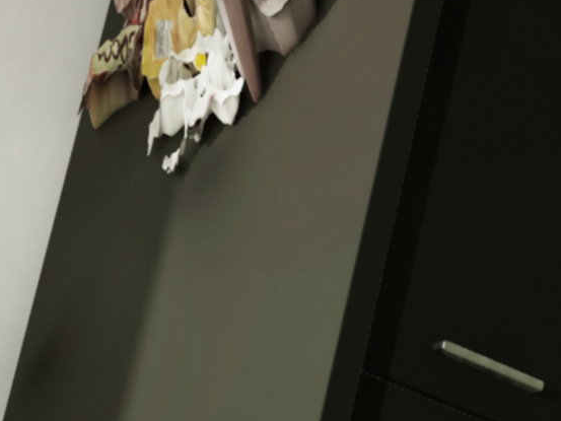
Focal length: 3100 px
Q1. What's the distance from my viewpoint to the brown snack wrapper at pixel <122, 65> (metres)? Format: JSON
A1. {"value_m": 3.21}

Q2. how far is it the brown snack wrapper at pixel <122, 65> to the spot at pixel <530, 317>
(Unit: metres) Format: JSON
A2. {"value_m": 0.55}

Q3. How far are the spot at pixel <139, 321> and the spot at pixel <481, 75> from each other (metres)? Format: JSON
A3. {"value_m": 0.43}

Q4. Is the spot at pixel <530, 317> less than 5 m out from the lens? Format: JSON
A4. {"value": true}

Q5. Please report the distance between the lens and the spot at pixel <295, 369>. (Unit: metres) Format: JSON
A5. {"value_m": 2.79}

